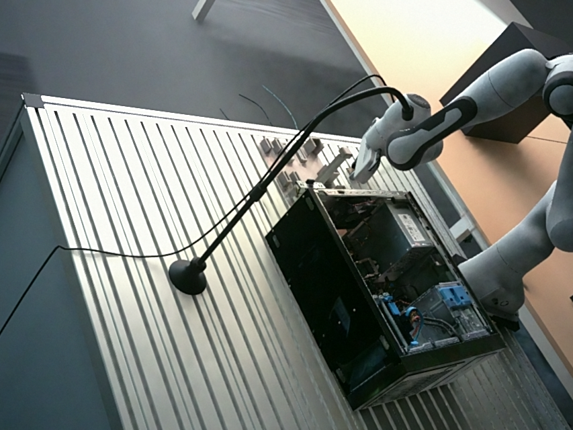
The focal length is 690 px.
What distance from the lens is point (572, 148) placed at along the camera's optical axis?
1562 mm

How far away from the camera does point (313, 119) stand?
110.5 cm

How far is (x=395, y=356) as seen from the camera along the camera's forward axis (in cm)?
127.9

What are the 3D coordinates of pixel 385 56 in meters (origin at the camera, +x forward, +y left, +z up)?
(2.762, -0.401, 0.639)

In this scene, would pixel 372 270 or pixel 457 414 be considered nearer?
pixel 457 414

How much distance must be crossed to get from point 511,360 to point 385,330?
66.1 centimetres

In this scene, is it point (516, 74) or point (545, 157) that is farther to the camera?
point (545, 157)

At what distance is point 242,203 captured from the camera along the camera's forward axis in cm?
157.8

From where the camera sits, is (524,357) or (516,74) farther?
(524,357)

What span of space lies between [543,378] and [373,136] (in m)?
2.098

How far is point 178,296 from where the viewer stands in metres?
1.301

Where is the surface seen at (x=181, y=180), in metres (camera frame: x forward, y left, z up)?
(1.513, 0.231, 0.076)

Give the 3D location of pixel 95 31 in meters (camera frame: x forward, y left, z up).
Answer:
(3.053, 0.850, 0.816)

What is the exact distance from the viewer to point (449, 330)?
148.4 cm

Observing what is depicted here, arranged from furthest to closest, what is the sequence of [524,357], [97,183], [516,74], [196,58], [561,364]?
[196,58]
[561,364]
[524,357]
[516,74]
[97,183]

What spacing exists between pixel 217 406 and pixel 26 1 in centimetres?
232.8

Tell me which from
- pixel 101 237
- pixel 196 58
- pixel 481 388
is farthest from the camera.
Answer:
pixel 196 58

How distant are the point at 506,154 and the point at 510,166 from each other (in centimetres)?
7.3

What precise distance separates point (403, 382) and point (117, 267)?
0.582 meters

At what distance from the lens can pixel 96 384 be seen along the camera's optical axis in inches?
46.52

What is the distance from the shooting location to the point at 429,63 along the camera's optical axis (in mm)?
2985

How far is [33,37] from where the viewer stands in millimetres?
2790

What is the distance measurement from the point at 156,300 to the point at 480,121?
864mm
